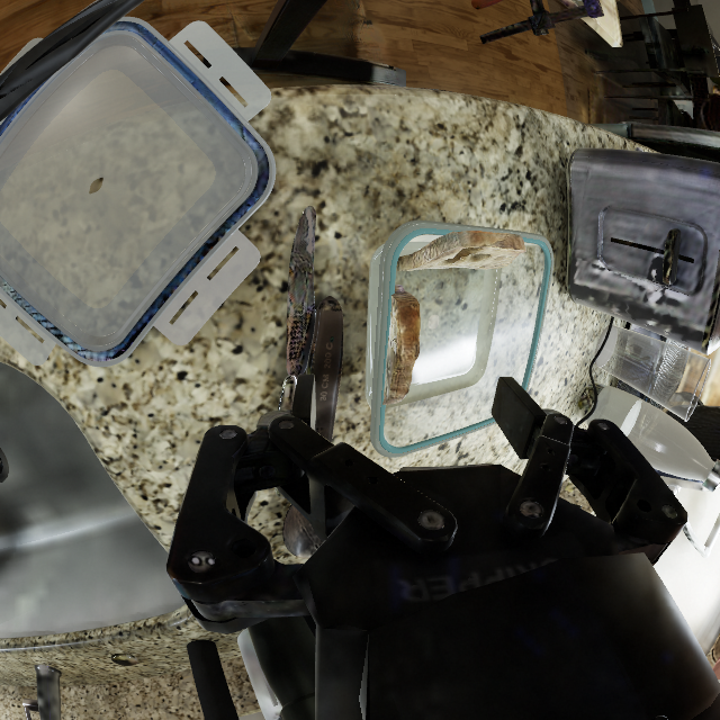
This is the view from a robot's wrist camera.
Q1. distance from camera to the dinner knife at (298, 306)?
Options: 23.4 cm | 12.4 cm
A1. 23.4 cm

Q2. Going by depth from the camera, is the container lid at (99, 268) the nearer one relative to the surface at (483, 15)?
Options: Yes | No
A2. Yes

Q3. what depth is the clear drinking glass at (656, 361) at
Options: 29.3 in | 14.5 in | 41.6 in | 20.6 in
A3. 14.5 in

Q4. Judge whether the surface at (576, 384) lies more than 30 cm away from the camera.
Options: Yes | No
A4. Yes

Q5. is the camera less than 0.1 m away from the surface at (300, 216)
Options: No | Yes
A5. No

